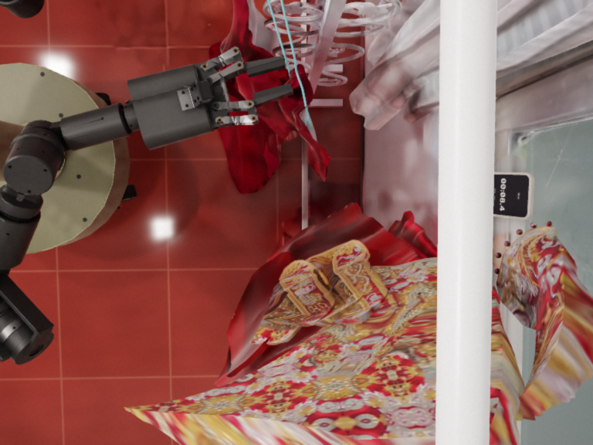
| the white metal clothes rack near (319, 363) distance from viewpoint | 0.48 metres |
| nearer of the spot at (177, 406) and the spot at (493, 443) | the spot at (493, 443) |
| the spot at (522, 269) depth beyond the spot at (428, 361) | 0.18 metres |
